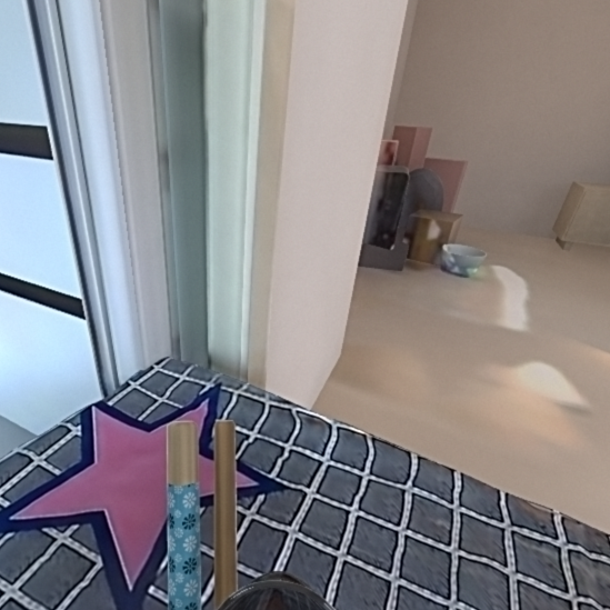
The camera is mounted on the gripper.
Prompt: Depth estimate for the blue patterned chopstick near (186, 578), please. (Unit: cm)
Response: Depth: 9.4 centimetres.

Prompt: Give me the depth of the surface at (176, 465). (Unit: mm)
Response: The surface at (176, 465) sits about 99 millimetres away.

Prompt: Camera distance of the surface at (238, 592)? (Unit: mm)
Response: About 64 millimetres.

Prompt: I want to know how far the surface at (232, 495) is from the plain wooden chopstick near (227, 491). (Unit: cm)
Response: Straight line: 0.2 centimetres.

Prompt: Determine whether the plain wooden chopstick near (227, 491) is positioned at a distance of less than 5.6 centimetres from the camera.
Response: No

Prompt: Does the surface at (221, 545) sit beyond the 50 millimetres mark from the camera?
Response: Yes

